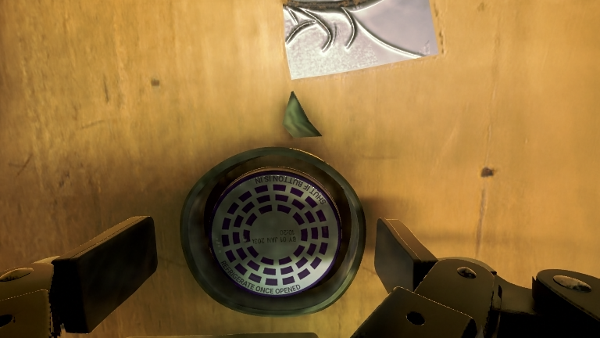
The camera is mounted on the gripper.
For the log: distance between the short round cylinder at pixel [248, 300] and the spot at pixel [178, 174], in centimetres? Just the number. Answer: 7.1
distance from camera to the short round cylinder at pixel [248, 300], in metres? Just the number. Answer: 0.139
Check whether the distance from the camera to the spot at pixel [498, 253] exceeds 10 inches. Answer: no
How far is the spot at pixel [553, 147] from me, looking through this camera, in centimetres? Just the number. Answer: 14.3
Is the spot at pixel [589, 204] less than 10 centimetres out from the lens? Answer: no
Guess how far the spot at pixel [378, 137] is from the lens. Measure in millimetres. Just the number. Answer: 142
